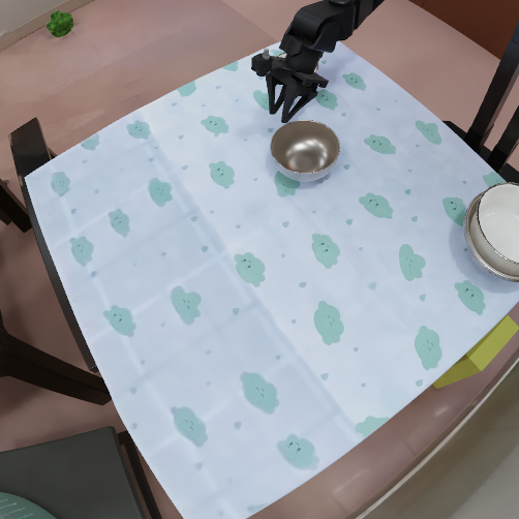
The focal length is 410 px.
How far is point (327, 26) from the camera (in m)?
0.626
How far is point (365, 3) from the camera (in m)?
0.710
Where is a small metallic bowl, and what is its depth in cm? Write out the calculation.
Position in the image: (296, 149)
Opposite edges: (270, 150), (340, 150)
Span in pixels = 340 - 270 = 70 px
Real span ≈ 13.0 cm
Depth = focal length · real span / span in pixels = 410 · 13.0 / 70 = 76.1 cm
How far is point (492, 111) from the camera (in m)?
1.047
